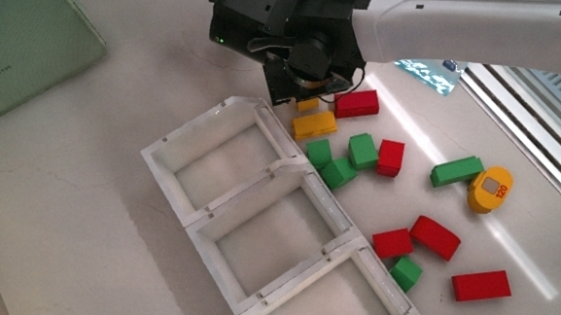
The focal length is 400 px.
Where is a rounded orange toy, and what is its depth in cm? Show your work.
Location: (479, 201)
Edges: (475, 211), (502, 167)
Size in pixels = sqrt((502 - 475)^2 + (211 - 167)^2) = 52 px
True size: about 6.9 cm
Distance from the camera = focal length * true size / size in pixels = 400 * 6.9 / 52 = 53.1 cm
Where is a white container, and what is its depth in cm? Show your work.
Location: (262, 258)
Edges: (210, 273), (331, 193)
Size in pixels = sqrt((331 - 210)^2 + (273 - 193)^2) = 145 px
True size: about 18.4 cm
Distance from the camera = focal length * true size / size in pixels = 400 * 18.4 / 145 = 50.8 cm
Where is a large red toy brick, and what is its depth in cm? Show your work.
Location: (365, 105)
Edges: (334, 106), (377, 101)
Size in pixels = sqrt((377 - 334)^2 + (106 - 101)^2) = 43 px
True size: about 6.4 cm
Distance from the camera = focal length * true size / size in pixels = 400 * 6.4 / 43 = 59.5 cm
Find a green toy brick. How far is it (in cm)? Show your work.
Location: (368, 154)
Edges: (357, 135), (367, 168)
Size in pixels = sqrt((367 - 357)^2 + (168 - 135)^2) = 34 px
True size: about 4.9 cm
Distance from the camera = focal length * true size / size in pixels = 400 * 4.9 / 34 = 57.6 cm
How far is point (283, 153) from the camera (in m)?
0.56
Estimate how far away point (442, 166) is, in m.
0.55
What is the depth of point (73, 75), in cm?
64.9
